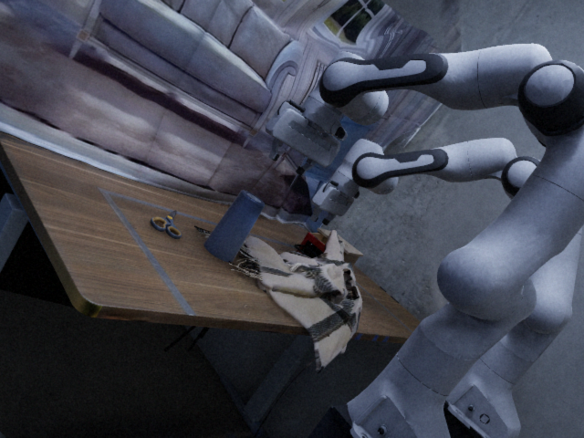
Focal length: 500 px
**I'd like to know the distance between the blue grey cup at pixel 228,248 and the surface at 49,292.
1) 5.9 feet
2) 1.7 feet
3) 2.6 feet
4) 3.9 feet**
3

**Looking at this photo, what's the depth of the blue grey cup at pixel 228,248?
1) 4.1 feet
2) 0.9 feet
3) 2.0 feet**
1

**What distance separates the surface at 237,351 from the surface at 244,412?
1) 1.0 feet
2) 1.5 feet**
1

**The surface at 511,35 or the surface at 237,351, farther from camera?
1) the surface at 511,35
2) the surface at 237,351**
2

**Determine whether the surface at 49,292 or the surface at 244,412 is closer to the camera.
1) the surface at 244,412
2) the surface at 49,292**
2

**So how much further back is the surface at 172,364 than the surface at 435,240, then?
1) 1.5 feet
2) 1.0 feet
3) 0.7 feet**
2

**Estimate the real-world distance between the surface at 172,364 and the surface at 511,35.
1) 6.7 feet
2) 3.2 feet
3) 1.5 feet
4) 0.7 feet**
1

